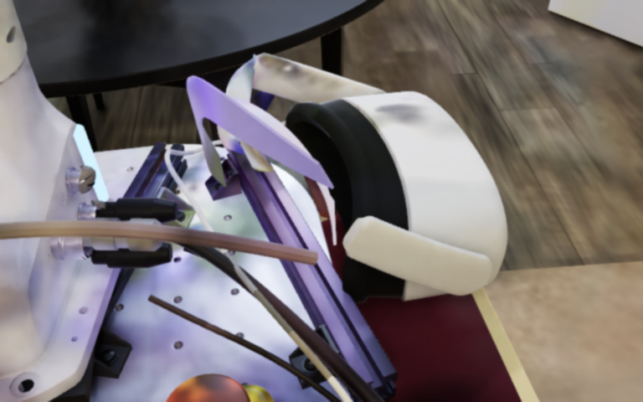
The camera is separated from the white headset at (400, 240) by 39.9cm.
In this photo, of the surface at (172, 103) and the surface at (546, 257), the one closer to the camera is the surface at (546, 257).
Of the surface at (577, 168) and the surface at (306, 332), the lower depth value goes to the surface at (306, 332).
